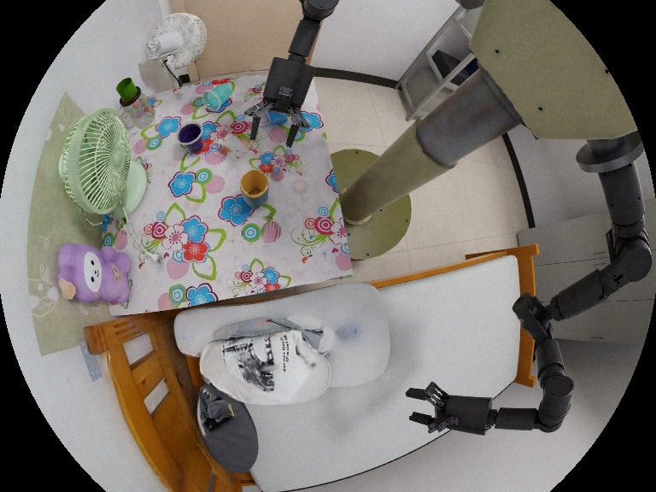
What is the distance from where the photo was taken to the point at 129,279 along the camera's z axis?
0.454 meters

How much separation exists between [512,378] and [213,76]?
3.220 meters

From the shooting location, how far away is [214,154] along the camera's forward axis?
56.0 centimetres

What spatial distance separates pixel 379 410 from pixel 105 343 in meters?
1.007

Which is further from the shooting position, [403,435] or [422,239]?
[422,239]

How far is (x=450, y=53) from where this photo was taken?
4.012 feet

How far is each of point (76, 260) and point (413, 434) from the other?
1.446 m

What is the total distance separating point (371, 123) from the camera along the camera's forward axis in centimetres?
159.8

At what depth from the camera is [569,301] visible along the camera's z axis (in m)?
0.282

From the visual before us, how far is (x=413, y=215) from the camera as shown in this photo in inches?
62.05

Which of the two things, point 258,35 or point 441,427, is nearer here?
point 441,427

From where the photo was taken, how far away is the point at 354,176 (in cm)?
109.8

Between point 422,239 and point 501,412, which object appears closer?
point 501,412

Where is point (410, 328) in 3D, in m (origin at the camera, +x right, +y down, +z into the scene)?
(0.345, 0.345, 0.871)

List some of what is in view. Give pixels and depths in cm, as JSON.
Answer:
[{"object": "white printed cloth", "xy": [282, 361], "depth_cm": 64.1}, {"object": "dark teal cup", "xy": [252, 196], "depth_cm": 47.4}, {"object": "white fan", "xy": [166, 45], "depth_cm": 49.1}, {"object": "turquoise clear plastic cup", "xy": [218, 96], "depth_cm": 51.6}, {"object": "light green desk fan", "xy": [82, 171], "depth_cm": 22.4}, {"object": "purple plush rabbit", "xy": [105, 283], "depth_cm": 35.2}]

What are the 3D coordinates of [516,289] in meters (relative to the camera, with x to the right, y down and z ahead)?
(1.236, 0.283, 1.122)

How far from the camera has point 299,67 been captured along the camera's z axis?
373 mm

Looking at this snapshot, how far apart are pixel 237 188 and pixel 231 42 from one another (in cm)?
140.4
